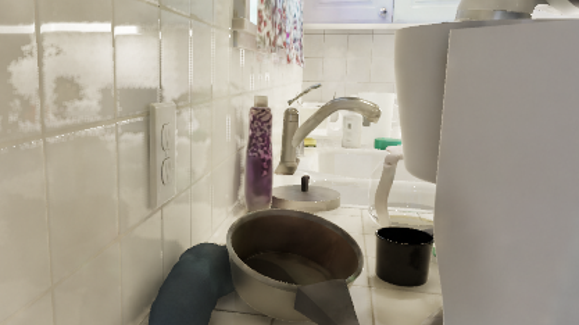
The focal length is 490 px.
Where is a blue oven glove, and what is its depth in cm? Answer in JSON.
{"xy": [186, 279], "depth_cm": 53.4}
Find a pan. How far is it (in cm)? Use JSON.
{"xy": [278, 249], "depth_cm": 67.9}
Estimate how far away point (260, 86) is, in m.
1.21
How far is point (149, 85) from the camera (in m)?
0.52
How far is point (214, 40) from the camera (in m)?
0.76
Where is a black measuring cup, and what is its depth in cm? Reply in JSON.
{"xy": [396, 245], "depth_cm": 64.4}
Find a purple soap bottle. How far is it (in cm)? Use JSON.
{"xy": [261, 146], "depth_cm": 97.3}
